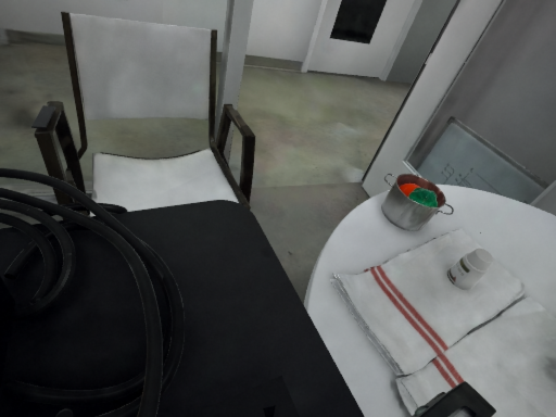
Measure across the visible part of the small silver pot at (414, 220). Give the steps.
Actual size ≈ 11.0 cm
Edges: (417, 175), (417, 231)
Apparent size = 231 − 175 = 56 px
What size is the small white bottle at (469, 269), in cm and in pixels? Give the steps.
Actual size ≈ 7.1 cm
Edges: (454, 285), (487, 252)
Apparent size = √((487 − 454)² + (285 − 252)²) = 47 px
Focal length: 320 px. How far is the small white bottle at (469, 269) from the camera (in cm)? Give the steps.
Distance from the camera = focal length × actual size / apparent size = 320 × 7.1 / 47 = 48.3 cm
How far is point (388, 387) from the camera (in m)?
0.37
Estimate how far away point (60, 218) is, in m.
1.26
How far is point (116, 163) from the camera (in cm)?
103.3
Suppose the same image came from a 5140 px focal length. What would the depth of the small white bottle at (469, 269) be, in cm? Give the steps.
Distance from the camera = focal length × actual size / apparent size = 5140 × 7.1 / 47 = 776.5 cm
